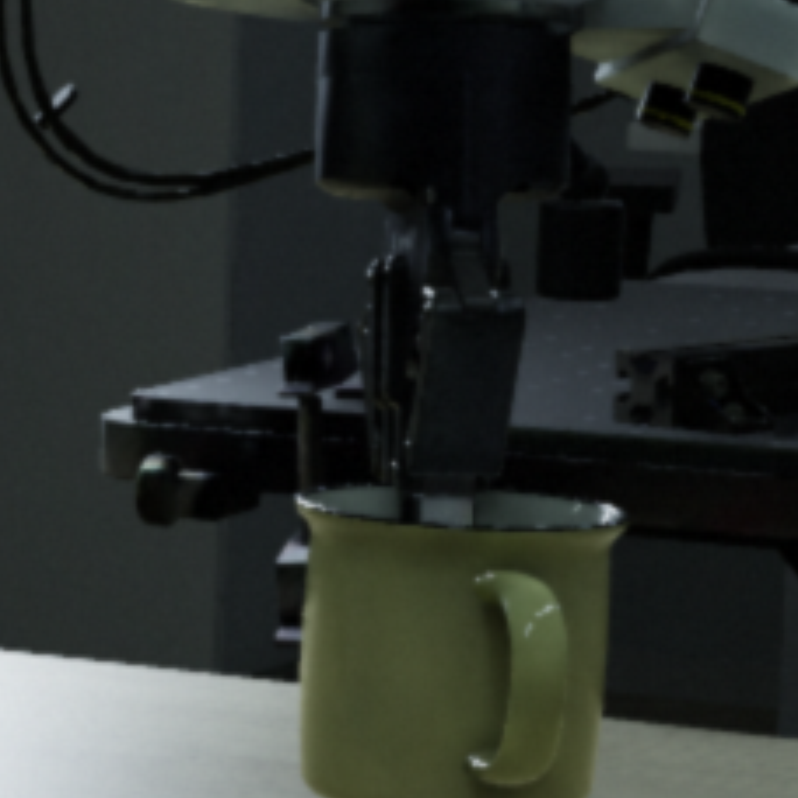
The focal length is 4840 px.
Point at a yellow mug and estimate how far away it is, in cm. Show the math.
Pixel: (474, 673)
Edges: (301, 651), (605, 660)
Apparent size = √((605 − 301)² + (660 − 651)²) = 304 px
Real size ≈ 8.6 cm
Distance from the camera = focal length × real size ÷ apparent size = 4840 × 8.6 ÷ 304 = 136.9 cm
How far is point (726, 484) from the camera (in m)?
1.93
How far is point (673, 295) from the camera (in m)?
2.50
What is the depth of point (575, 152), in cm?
244.2
